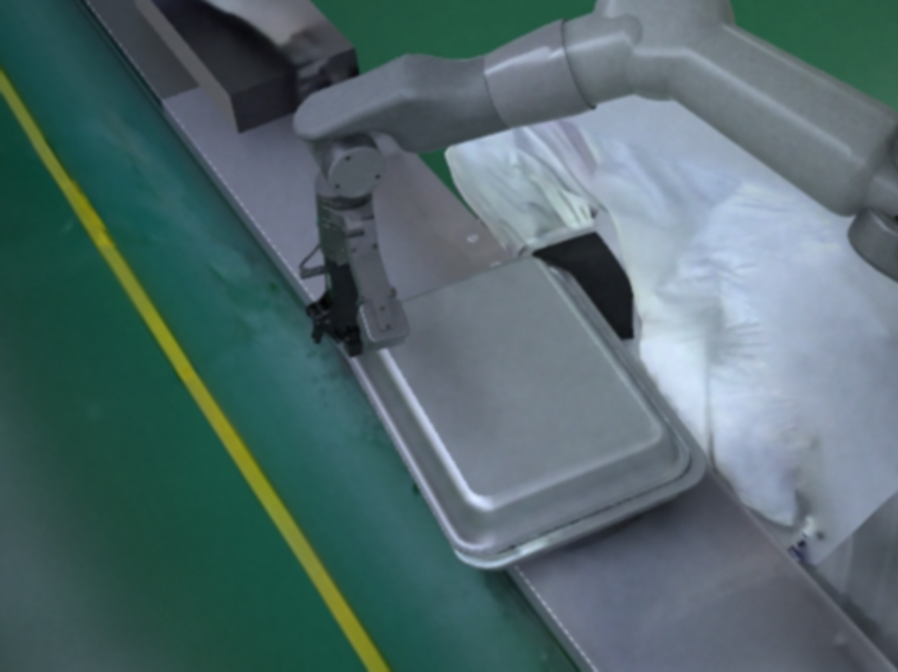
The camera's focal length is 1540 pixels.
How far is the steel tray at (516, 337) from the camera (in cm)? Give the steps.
True size ≈ 25.0 cm
Edge pixels: (406, 464), (614, 347)
Size in the image = √((614 − 406)² + (464 − 347)²) = 239 px
Distance = focal length × true size ÷ size in the image = 1540 × 25.0 ÷ 239 = 161.1 cm
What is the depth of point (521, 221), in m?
1.917
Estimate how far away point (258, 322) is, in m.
1.846
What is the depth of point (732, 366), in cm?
166.6
